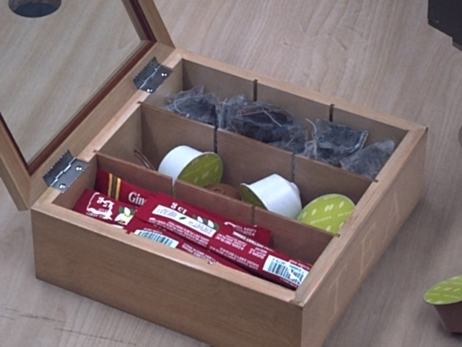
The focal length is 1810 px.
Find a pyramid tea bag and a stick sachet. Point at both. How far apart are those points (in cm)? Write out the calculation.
Pyramid tea bag: at (268, 121), depth ≈ 144.9 cm
Stick sachet: at (157, 212), depth ≈ 137.1 cm
Difference in the image plane ≈ 11.2 cm
Depth difference = 144.9 - 137.1 = 7.8 cm
Distance = √(difference in the image plane² + depth difference²) = √(11.2² + 7.8²) = 13.6 cm
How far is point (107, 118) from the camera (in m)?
1.444
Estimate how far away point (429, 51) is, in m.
1.637
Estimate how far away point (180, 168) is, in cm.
142.6
